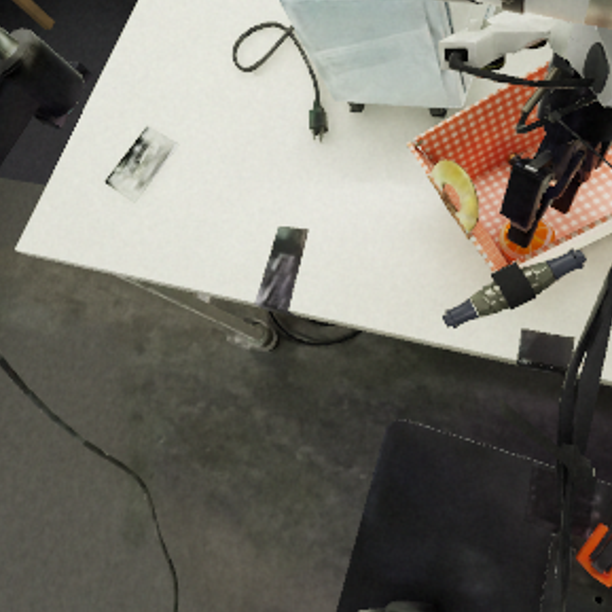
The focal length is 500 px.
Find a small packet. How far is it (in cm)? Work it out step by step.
Position in the image: (130, 185)
Endpoints: (119, 192), (163, 135)
Size in the image = sqrt((163 - 119)**2 + (192 - 135)**2) = 72 px
Actual size ~ 12.0 cm
Distance = focal length * actual size / size in the image = 500 * 12.0 / 72 = 83.3 cm
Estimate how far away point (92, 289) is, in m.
1.890
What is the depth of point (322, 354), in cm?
144.3
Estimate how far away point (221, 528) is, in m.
1.368
